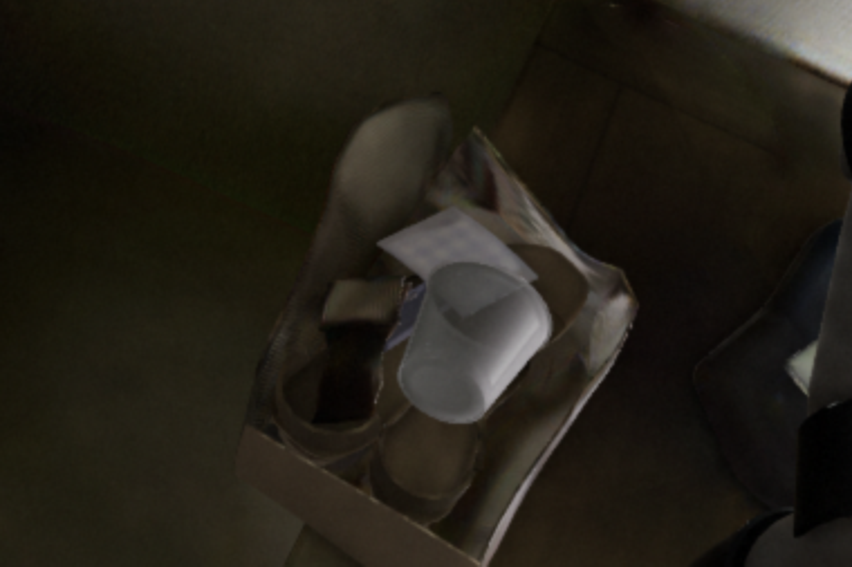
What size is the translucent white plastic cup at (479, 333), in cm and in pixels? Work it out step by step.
Actual size ≈ 10.3 cm
Opposite edges: (452, 423), (501, 267)
Size in pixels = √((501 - 452)² + (423 - 267)²) = 164 px
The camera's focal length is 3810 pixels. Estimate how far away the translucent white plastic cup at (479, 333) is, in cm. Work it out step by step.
Distance from the camera = focal length · actual size / size in pixels = 3810 · 10.3 / 164 = 239.3 cm
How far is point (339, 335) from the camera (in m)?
2.412
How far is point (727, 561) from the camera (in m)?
1.878
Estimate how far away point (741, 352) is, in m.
2.578
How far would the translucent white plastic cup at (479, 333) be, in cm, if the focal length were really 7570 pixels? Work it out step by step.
Distance from the camera = focal length · actual size / size in pixels = 7570 · 10.3 / 164 = 475.4 cm
